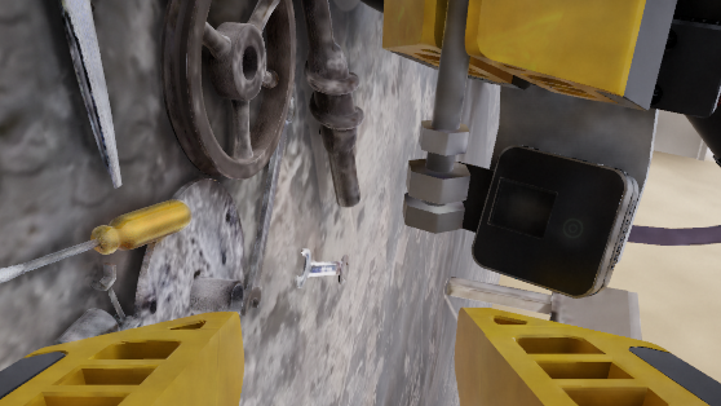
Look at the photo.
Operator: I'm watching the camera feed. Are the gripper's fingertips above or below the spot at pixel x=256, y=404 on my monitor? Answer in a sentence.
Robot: In the picture, the gripper's fingertips are above the spot at pixel x=256, y=404.
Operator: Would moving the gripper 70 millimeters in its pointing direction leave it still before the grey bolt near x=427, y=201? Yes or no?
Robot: no
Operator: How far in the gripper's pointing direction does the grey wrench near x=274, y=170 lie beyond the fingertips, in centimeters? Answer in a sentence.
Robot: Projected onto the approach axis, the distance from the fingertips to the grey wrench near x=274, y=170 comes to 38.7 centimeters.
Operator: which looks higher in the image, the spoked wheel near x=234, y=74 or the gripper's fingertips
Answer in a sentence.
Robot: In the image, the spoked wheel near x=234, y=74 appears higher than the gripper's fingertips.
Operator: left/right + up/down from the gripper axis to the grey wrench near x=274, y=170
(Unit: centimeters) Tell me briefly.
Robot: It's 6.3 centimeters left and 13.3 centimeters down.
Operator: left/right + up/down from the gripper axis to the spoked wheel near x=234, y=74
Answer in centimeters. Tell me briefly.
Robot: Move 7.4 centimeters left and 3.7 centimeters down.
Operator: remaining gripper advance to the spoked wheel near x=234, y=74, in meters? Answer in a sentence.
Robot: The spoked wheel near x=234, y=74 lies ahead of the gripper tips, along the gripper axis, by 0.312 meters.
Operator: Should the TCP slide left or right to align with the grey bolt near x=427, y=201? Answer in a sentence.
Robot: To bring the tool in line with the grey bolt near x=427, y=201, nudge it right.
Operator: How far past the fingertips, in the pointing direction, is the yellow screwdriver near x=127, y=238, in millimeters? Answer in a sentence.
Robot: Moving straight along its axis, the tool tip reaches the level of the yellow screwdriver near x=127, y=238 after 195 millimeters.
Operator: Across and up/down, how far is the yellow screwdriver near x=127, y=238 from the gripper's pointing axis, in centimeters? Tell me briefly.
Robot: The gripper should go 11.4 centimeters left and 8.6 centimeters down.
